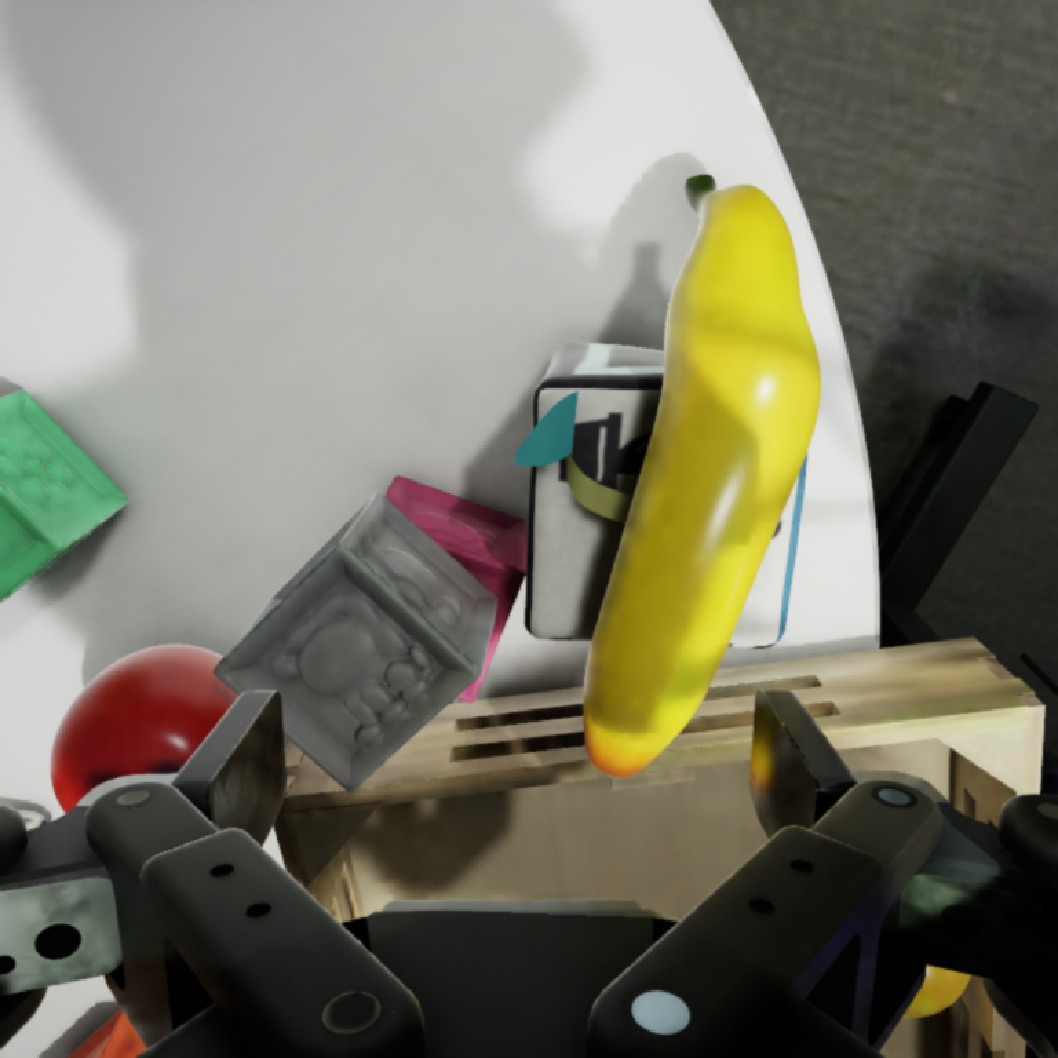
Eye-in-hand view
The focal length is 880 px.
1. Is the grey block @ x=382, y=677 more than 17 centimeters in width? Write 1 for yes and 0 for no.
0
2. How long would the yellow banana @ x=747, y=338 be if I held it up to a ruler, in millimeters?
155 millimeters
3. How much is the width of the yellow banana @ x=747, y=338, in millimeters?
38 millimeters
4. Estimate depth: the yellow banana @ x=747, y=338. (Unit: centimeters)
21.8 centimeters
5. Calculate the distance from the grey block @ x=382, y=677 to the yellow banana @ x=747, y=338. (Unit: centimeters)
13.3 centimeters
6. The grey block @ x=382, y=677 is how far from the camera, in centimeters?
24.7 centimeters
